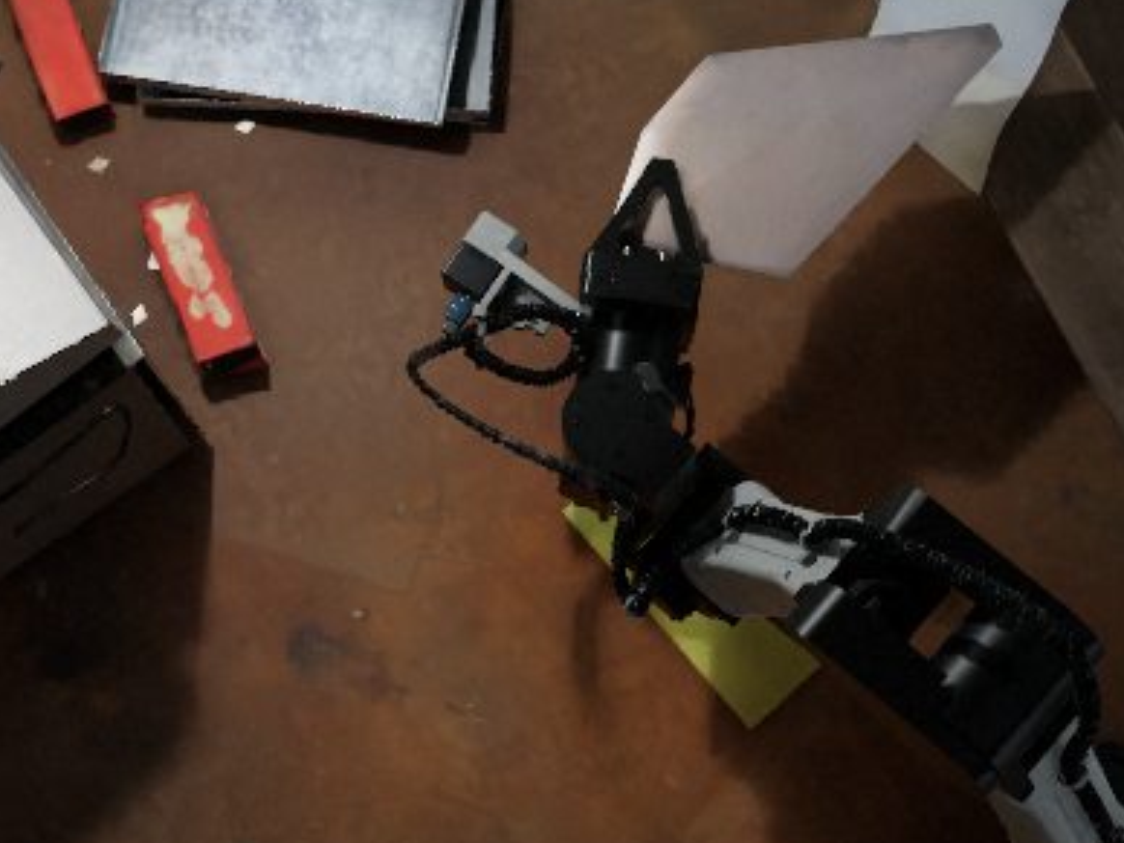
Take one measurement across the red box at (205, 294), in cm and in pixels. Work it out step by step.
Actual size ≈ 12.3 cm
Edge pixels: (167, 197), (236, 373)
Size in the image = √((236 − 167)² + (373 − 197)²) = 189 px
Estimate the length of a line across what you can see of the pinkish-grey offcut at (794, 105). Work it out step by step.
Actual size ≈ 11.3 cm
Edge pixels: (735, 52), (877, 181)
Size in the image = √((877 − 735)² + (181 − 52)²) = 192 px
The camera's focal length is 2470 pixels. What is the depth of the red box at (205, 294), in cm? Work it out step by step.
Distance = focal length × actual size / size in the image = 2470 × 12.3 / 189 = 160.7 cm
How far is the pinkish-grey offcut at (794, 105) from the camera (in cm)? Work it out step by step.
Distance = focal length × actual size / size in the image = 2470 × 11.3 / 192 = 145.4 cm
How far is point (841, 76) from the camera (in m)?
1.441
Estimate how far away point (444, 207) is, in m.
1.624
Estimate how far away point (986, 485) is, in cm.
155.5
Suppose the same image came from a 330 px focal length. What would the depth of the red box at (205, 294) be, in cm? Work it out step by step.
Distance = focal length × actual size / size in the image = 330 × 12.3 / 189 = 21.5 cm
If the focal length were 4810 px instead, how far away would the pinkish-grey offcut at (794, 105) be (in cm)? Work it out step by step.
Distance = focal length × actual size / size in the image = 4810 × 11.3 / 192 = 283.1 cm
